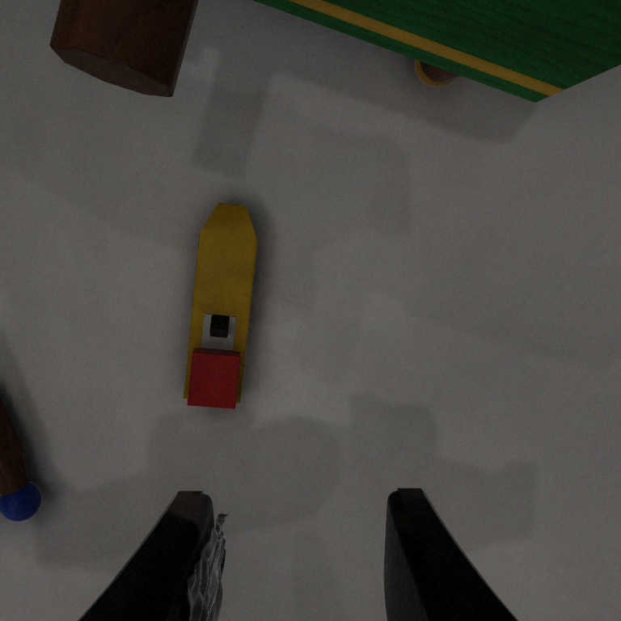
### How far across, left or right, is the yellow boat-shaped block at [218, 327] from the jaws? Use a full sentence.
Compared with the fingertips, the yellow boat-shaped block at [218, 327] sits off to the side by 0.9 in to the left.

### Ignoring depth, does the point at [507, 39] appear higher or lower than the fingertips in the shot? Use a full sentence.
The point at [507, 39] is higher in the shot.

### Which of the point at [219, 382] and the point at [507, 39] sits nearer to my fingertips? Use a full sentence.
Of the point at [219, 382] and the point at [507, 39], the fingers are closer to the point at [219, 382].

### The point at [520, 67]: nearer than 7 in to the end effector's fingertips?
Yes.

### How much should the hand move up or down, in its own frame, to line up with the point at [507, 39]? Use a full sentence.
The up/down move of the end effector in its own frame that lines it up with the point at [507, 39] is 3.3 in up.

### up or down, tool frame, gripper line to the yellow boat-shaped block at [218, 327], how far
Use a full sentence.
In the gripper's frame, the yellow boat-shaped block at [218, 327] sits relative to its pointing line, up or down, at 0.6 in up.

